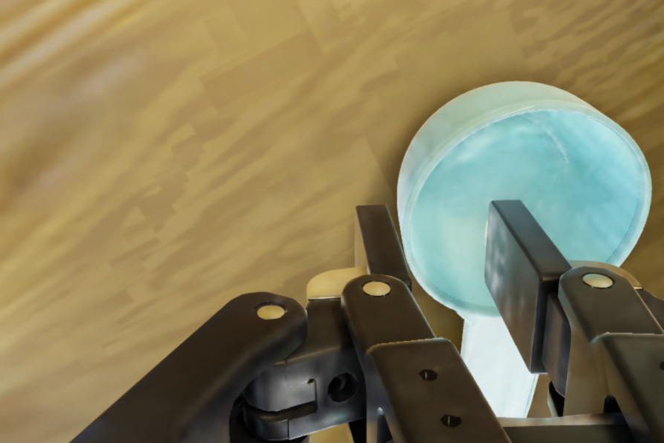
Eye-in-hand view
> Tell me the horizontal and vertical moves to align the end effector with the point at [138, 40]. [centimetres] A rough figure will do. Return JSON. Use signs: + is right and down.
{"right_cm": -7, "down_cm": -4}
> Tell me the horizontal and vertical moves to align the end effector with the point at [641, 192]. [centimetres] A rough figure will do. Return JSON. Use signs: + is right and down.
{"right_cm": 5, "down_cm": -1}
> Estimate how far the point at [98, 231] sits to the left or right of the gripper tips. [centimetres] A rough figure will do. Return JSON. Positive means right.
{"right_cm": -9}
